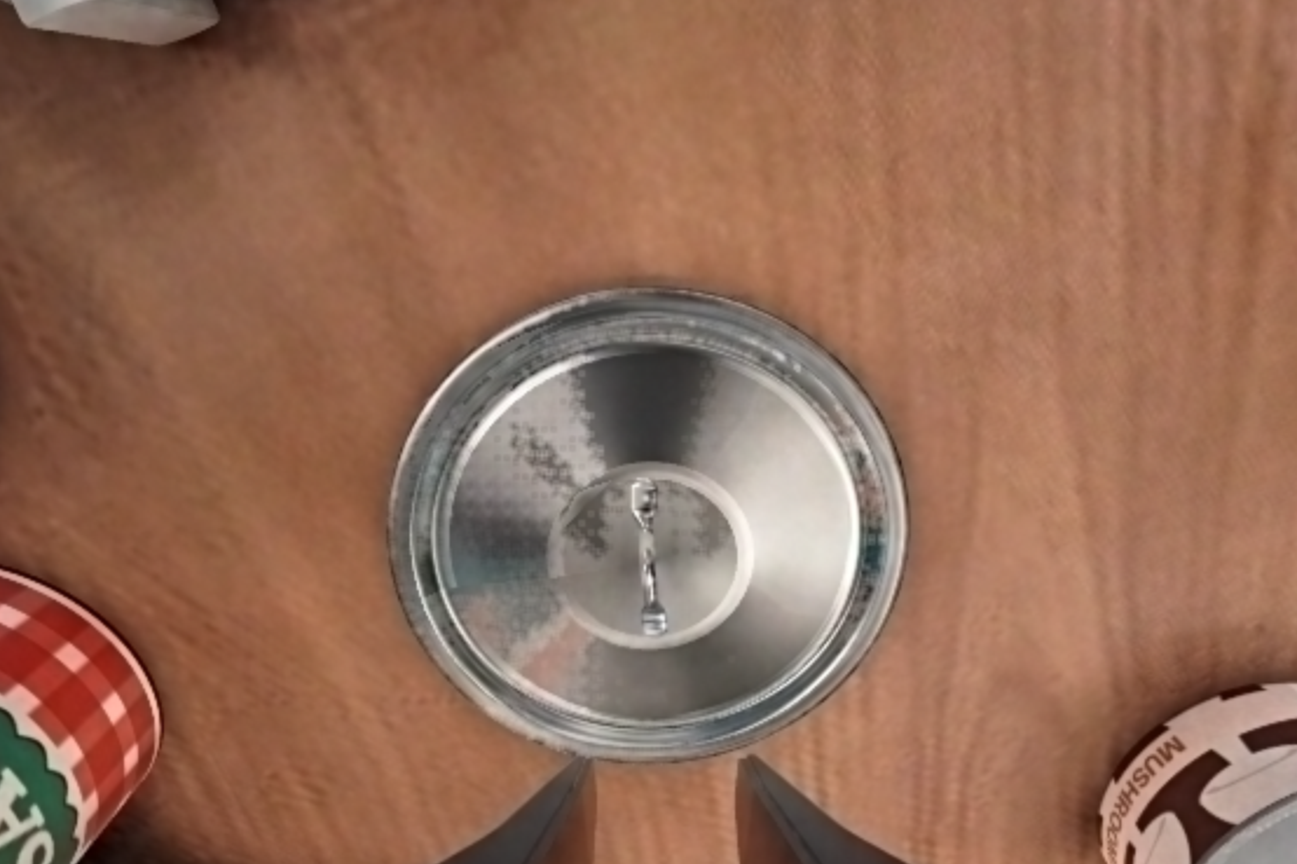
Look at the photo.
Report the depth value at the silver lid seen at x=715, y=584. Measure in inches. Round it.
6in

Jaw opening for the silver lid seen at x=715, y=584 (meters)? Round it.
0.10m

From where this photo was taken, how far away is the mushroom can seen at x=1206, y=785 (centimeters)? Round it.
16cm

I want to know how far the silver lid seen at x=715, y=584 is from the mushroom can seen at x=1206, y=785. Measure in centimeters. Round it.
11cm

